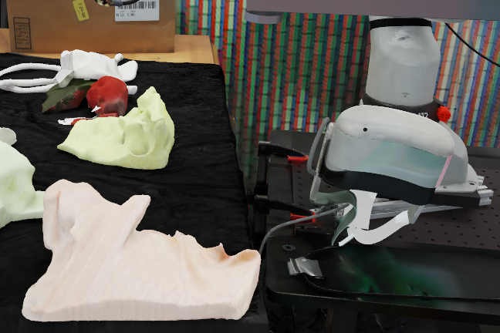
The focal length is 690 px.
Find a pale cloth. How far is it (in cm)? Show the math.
Position in the image: (81, 284)
Opposite edges: (48, 249), (255, 288)
Size in the image = √((255 - 48)² + (288 - 249)²) = 211 px
Actual size ≈ 25.1 cm
Distance = focal length · actual size / size in the image = 690 · 25.1 / 211 = 82.1 cm
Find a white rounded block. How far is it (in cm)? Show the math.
Position in the image: (349, 161)
Opposite edges: (317, 165), (434, 195)
Size in the image = √((434 - 317)² + (195 - 165)²) = 121 px
Actual size ≈ 17.1 cm
Distance = focal length · actual size / size in the image = 690 · 17.1 / 121 = 97.5 cm
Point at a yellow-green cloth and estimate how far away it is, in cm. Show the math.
Position in the image: (122, 147)
Opposite edges: (87, 160), (171, 120)
Size in the image = √((171 - 87)² + (160 - 120)²) = 93 px
Actual size ≈ 15.4 cm
Distance = focal length · actual size / size in the image = 690 · 15.4 / 93 = 114.3 cm
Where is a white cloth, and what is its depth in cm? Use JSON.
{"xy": [69, 69], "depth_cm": 138.0}
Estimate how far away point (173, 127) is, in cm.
116.2
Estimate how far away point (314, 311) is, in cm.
221.6
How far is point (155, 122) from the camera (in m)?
1.098
